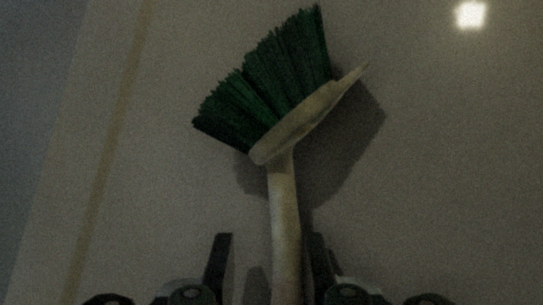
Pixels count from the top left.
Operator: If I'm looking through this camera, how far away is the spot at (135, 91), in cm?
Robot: 22.3 cm
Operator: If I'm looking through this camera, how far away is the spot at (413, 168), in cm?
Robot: 15.8 cm
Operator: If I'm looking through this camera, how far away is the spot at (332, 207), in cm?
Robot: 16.9 cm
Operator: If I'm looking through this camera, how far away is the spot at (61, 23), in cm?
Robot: 39.4 cm
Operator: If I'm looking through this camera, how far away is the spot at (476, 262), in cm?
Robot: 14.5 cm
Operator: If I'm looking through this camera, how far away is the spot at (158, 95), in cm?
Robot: 21.5 cm
